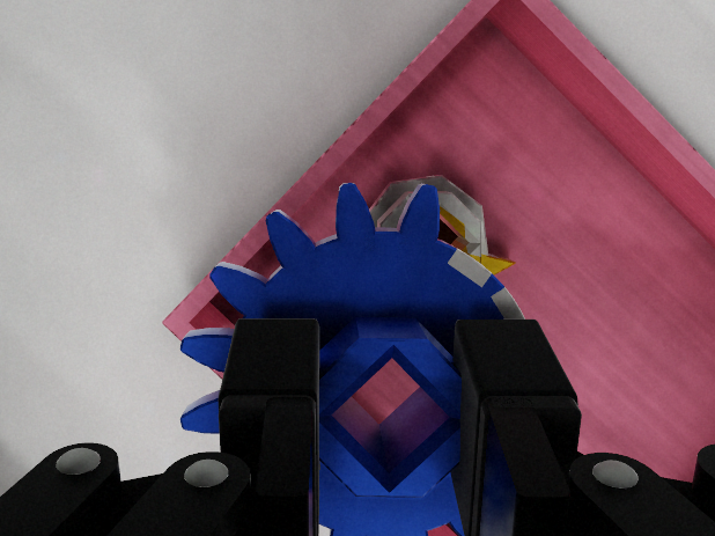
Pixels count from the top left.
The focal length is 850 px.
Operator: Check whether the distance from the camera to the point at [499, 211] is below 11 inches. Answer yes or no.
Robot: yes
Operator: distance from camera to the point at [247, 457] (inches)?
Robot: ~2.9 inches
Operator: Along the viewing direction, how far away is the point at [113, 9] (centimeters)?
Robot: ~14.7 centimeters
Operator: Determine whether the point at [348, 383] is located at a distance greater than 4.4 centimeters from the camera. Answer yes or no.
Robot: yes
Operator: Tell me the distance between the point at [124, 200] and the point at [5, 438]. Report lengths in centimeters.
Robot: ~4.9 centimeters
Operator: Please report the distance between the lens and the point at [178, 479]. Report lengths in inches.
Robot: ~2.6 inches
